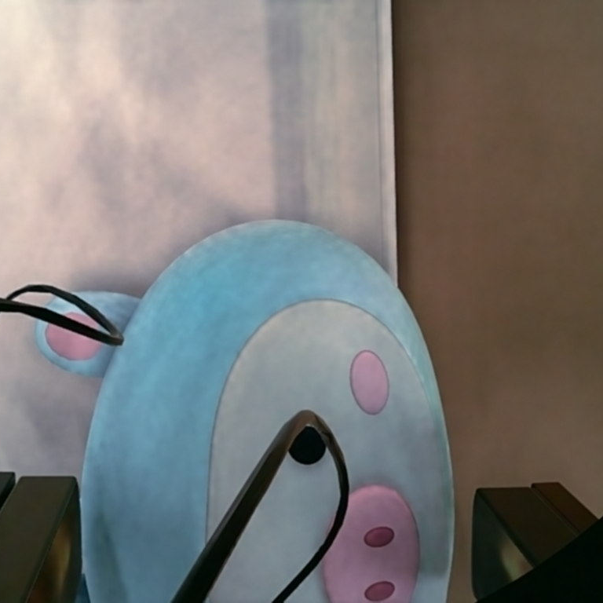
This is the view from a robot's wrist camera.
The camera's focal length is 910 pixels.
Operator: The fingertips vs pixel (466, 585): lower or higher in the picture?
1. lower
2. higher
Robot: 2
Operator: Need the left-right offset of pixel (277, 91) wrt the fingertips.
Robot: right by 0.003 metres
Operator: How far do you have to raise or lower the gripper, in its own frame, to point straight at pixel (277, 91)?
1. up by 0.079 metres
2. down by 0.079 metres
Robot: 1
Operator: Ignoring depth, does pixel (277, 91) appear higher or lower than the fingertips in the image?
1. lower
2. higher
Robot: 2
